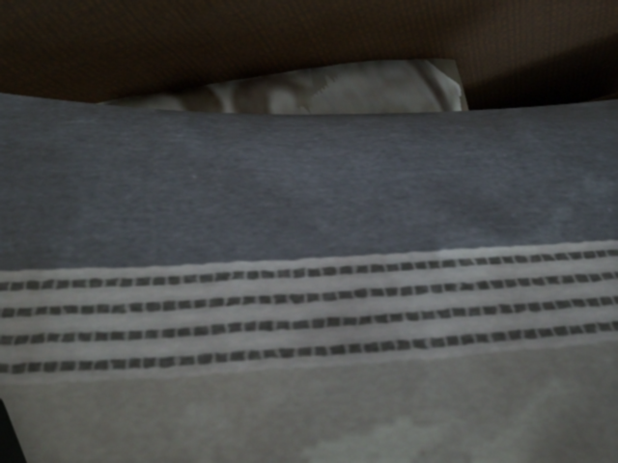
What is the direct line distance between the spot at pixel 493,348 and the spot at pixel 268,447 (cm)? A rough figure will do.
5 cm
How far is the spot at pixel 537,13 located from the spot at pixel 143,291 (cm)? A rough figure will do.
34 cm
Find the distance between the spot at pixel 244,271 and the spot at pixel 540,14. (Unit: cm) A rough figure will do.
33 cm
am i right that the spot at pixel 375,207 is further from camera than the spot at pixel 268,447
yes
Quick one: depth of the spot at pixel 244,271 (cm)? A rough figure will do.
14 cm
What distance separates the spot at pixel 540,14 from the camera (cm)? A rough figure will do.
38 cm
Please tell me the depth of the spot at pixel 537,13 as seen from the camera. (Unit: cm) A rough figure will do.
38 cm
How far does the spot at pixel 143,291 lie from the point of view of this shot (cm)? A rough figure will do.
13 cm
